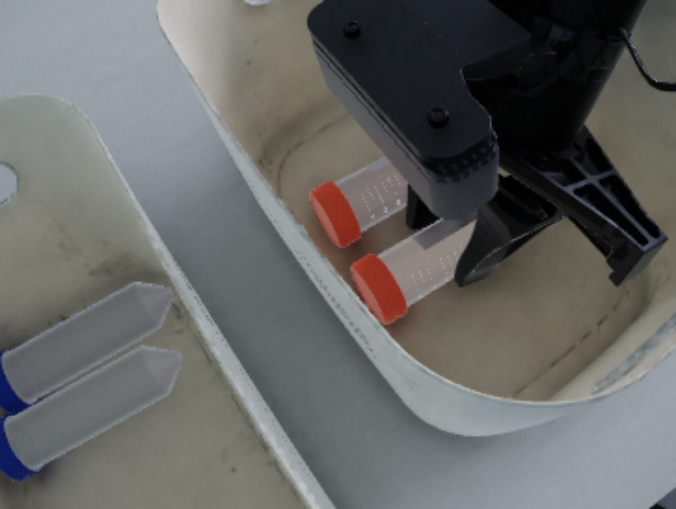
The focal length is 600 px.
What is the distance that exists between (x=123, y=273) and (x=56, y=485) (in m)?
0.12

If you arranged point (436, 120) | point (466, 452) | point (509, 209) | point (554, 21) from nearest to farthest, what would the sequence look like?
1. point (436, 120)
2. point (554, 21)
3. point (509, 209)
4. point (466, 452)

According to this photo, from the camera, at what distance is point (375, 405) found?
11.49 inches

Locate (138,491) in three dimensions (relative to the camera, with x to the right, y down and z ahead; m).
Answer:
(-0.103, 0.122, 0.282)

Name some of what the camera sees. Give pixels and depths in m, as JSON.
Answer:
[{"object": "blue capped tube", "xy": [153, 368], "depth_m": 0.281}]

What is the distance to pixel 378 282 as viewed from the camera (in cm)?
27.9

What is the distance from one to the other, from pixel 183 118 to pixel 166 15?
159 mm

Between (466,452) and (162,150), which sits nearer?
(466,452)

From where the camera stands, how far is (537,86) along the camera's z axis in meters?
0.18

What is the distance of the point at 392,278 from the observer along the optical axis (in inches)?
11.01

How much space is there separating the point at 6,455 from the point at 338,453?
0.17 metres

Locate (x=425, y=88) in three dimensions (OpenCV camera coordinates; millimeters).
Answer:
(24, -46, 161)

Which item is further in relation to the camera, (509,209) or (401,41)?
(509,209)

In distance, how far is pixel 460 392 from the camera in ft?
0.48

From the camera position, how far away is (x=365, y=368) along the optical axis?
0.986ft

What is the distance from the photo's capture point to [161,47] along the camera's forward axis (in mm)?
415

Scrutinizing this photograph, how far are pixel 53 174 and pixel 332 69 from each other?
0.484 feet

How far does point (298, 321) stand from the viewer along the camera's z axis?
31.5 centimetres
